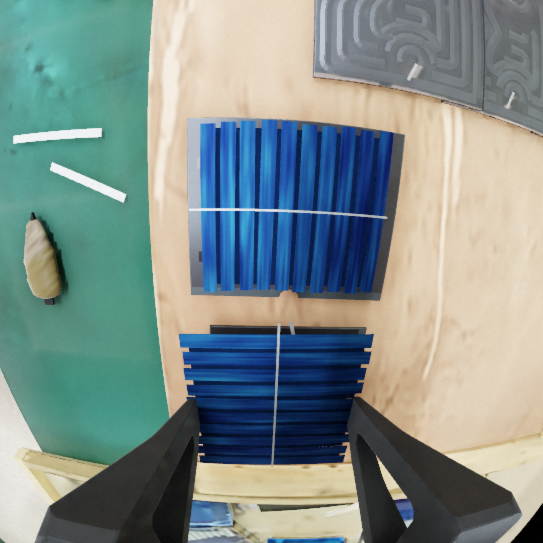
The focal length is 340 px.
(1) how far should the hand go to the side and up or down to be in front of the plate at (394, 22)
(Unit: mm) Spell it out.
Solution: right by forty-three millimetres, up by one hundred forty-seven millimetres
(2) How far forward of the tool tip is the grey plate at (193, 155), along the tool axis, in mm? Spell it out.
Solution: twenty-nine millimetres
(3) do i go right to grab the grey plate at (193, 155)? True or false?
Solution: false
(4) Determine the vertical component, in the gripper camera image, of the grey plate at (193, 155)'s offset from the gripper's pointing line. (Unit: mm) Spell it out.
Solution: up by ninety-one millimetres
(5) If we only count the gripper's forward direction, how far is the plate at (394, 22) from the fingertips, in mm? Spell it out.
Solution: twenty-nine millimetres
